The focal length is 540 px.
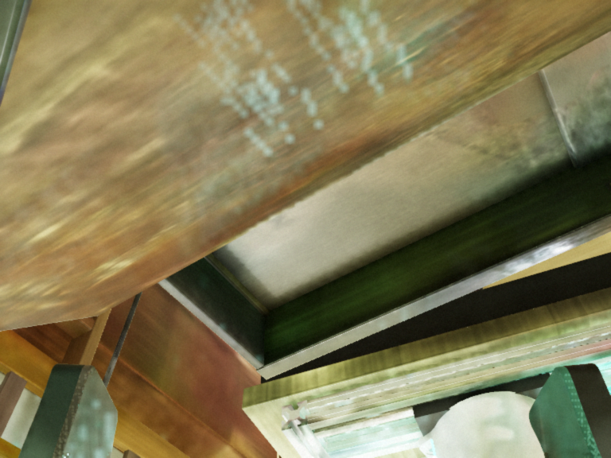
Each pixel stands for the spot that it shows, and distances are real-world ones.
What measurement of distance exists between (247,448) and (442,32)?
1.502 m

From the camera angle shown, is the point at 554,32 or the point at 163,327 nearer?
the point at 554,32

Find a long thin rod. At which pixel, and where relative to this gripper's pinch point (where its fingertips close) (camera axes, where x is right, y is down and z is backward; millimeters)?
[111,367], offset (-392, 256, -971)

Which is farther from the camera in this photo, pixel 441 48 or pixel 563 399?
pixel 441 48

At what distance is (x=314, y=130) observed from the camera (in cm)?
29.8

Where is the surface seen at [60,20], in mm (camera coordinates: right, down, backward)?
(-65, -56, -144)

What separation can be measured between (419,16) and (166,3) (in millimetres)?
116

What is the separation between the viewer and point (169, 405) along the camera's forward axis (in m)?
1.372

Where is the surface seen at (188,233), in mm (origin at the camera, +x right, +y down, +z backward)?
(-82, 3, -380)

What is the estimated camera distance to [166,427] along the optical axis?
1429 millimetres

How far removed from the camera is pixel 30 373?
0.997m

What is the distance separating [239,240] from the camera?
626 mm

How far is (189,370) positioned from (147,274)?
1.111 m

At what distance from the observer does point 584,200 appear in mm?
539

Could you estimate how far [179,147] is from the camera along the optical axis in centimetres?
24.6

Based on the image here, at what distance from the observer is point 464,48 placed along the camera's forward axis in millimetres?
279

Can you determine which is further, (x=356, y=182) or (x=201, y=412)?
(x=201, y=412)

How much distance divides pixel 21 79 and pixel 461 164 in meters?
0.482
